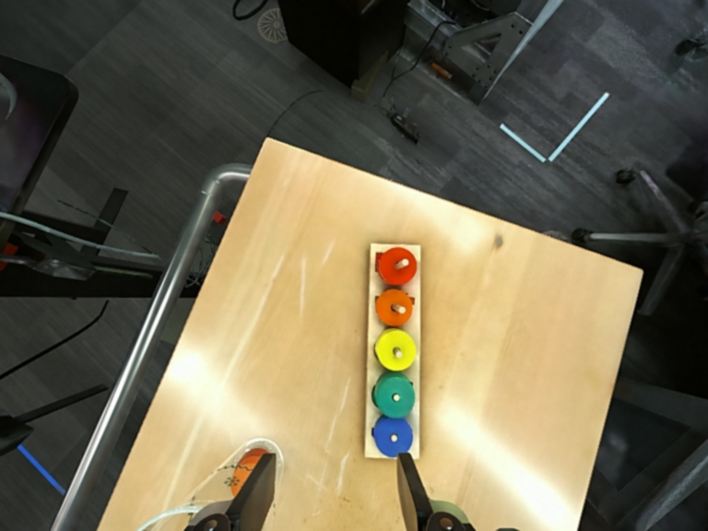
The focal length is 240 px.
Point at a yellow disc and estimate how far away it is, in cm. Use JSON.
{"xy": [391, 362], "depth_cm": 22.6}
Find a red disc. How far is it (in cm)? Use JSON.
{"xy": [391, 277], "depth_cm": 23.4}
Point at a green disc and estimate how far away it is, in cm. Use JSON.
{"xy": [397, 384], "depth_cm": 22.4}
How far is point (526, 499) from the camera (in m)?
0.24
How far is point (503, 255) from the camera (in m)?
0.27
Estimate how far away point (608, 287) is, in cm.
26.4
